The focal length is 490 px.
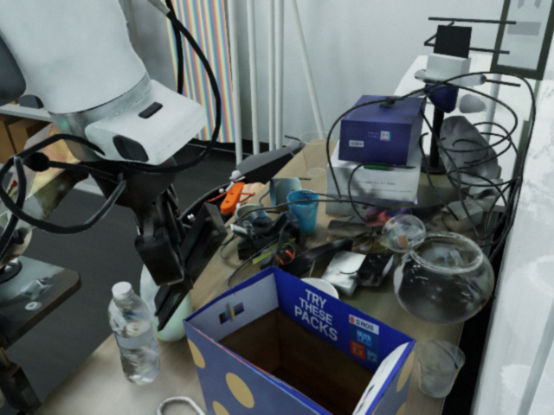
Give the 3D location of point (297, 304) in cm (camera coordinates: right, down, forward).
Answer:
(3.0, 14.5, 72.8)

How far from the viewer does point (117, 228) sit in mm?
2387

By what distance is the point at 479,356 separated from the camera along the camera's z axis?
1.619 m

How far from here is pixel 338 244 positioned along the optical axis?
1.100 meters

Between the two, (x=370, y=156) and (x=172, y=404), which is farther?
(x=370, y=156)

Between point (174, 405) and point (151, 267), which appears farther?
point (174, 405)

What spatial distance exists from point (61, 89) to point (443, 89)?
3.587 feet

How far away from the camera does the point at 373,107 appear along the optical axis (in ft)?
3.994

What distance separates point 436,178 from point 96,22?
1.222 metres

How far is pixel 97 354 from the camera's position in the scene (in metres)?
0.905

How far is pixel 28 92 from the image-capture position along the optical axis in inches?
14.94

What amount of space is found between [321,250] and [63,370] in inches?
43.07

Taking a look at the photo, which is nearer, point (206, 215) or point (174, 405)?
point (206, 215)

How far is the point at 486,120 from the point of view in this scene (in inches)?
60.38

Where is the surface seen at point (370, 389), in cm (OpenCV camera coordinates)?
(10.9, 21.3, 57.6)

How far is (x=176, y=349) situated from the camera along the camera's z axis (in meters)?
0.906

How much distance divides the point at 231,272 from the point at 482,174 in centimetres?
68.1
